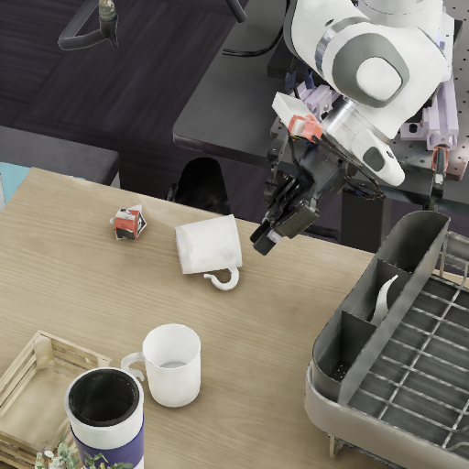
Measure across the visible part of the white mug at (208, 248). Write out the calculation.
Physical size ≈ 9.2 cm
Edges: (203, 220), (216, 287)
Size in the image = √((216 - 203)² + (287 - 220)²) = 68 px
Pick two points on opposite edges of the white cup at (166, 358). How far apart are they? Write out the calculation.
Physical size ≈ 9.8 cm
Edges: (145, 338), (198, 390)
Size in the image = √((198 - 145)² + (390 - 338)²) = 74 px
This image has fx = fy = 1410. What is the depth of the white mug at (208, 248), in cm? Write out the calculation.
Depth = focal length · physical size / size in the image = 1410 · 9.2 / 68 = 190.8 cm
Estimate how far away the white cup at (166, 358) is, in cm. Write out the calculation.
Depth = focal length · physical size / size in the image = 1410 · 9.8 / 74 = 186.7 cm
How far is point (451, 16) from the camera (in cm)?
236.9
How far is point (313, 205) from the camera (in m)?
1.84
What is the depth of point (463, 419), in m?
1.72
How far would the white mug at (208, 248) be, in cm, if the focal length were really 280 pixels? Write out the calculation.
Depth = focal length · physical size / size in the image = 280 · 9.2 / 68 = 37.9 cm
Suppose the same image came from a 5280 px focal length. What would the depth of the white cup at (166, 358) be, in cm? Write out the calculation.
Depth = focal length · physical size / size in the image = 5280 · 9.8 / 74 = 699.2 cm
